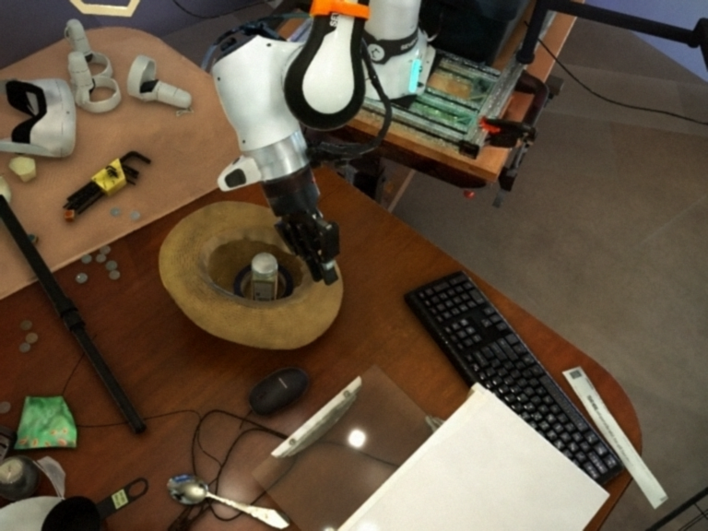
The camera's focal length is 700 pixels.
* **more distant of the long black bar @ column 56, row 293 / the vr controller @ column 77, row 58:** The vr controller
* **the vr headset @ column 44, row 104 or the black computer mouse @ column 275, row 392 farther away:** The vr headset
* **estimated depth of the surface at column 526, row 51:** 5.0 ft
